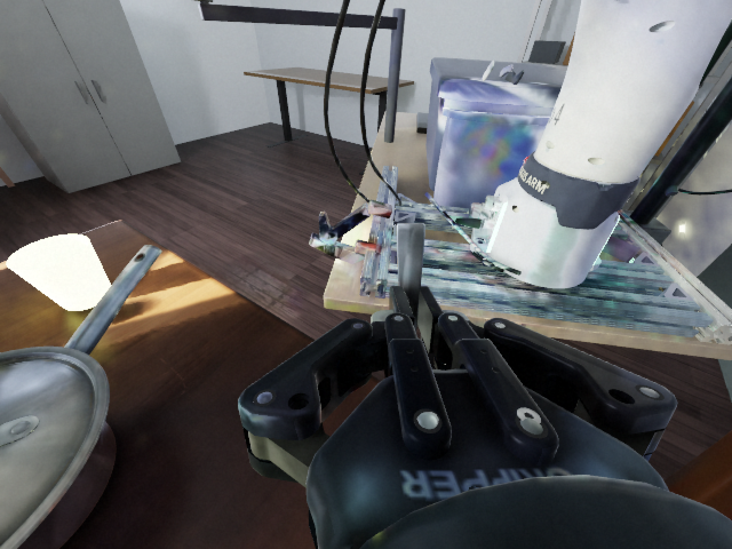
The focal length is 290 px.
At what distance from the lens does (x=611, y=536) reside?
1.23 inches

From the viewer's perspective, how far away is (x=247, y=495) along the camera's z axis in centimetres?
25.3

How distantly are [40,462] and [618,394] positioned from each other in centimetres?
32.9

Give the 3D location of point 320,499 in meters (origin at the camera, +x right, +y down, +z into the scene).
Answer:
(-0.010, 0.048, 0.061)

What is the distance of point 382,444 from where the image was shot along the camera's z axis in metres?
0.071

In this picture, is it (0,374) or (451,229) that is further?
(451,229)

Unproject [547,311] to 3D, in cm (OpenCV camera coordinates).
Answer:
(25.3, 5.2, 40.0)

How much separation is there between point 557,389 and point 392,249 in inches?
14.00

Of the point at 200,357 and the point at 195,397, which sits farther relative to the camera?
the point at 200,357

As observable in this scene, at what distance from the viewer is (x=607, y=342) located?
15.89 inches

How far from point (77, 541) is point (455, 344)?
1.127 ft

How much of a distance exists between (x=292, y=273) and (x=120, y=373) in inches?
50.97

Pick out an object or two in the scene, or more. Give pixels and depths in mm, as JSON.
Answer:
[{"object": "pale yellow cup", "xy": [80, 277], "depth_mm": 379}]

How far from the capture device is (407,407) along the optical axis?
0.242 feet

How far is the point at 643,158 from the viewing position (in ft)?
0.946

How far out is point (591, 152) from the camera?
0.959ft

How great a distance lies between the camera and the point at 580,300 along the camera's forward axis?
1.268 feet

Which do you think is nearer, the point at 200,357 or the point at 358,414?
the point at 358,414
